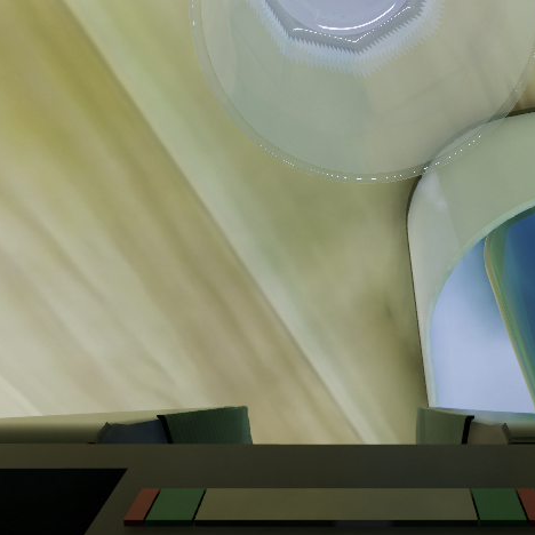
TCP to the surface at [113, 271], side/vertical/depth components?
=> The move is 9.7 centimeters to the left, 0.2 centimeters up and 15.6 centimeters forward.
TCP to the surface at [150, 15], side/vertical/depth components?
=> The move is 6.6 centimeters to the left, 9.8 centimeters up and 12.3 centimeters forward.
